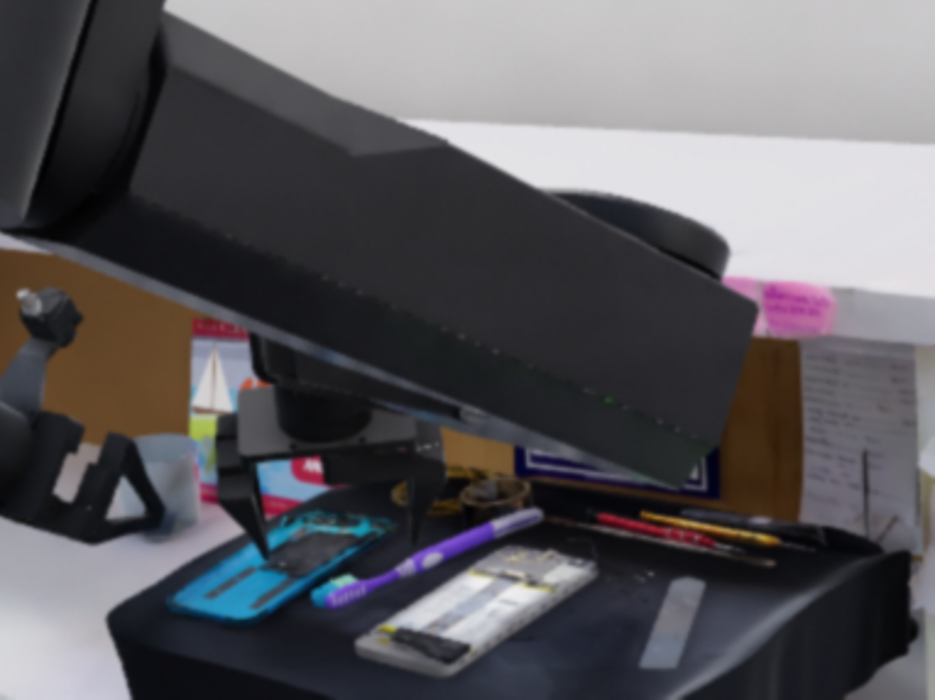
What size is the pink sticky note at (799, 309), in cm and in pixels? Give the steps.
Actual span: about 3.8 cm
Edge pixels: (763, 309), (829, 309)
Span in pixels = 829 - 763 = 66 px
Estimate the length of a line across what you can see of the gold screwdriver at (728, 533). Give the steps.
Actual span: about 10.9 cm
Edge pixels: (641, 516), (809, 550)
Span in pixels = sqrt((809 - 641)^2 + (550 - 516)^2) = 171 px
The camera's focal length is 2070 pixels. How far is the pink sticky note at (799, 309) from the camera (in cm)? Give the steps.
Depth = focal length * actual span / span in pixels = 2070 * 3.8 / 66 = 119.2 cm
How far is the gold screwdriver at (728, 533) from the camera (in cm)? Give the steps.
Depth = focal length * actual span / span in pixels = 2070 * 10.9 / 171 = 131.9 cm
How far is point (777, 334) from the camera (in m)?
1.161
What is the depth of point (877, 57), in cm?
149.3
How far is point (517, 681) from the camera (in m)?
1.127
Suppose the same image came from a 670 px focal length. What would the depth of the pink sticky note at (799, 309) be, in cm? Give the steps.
Depth = focal length * actual span / span in pixels = 670 * 3.8 / 66 = 38.6 cm
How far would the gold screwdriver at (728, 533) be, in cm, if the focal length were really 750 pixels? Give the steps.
Depth = focal length * actual span / span in pixels = 750 * 10.9 / 171 = 47.8 cm
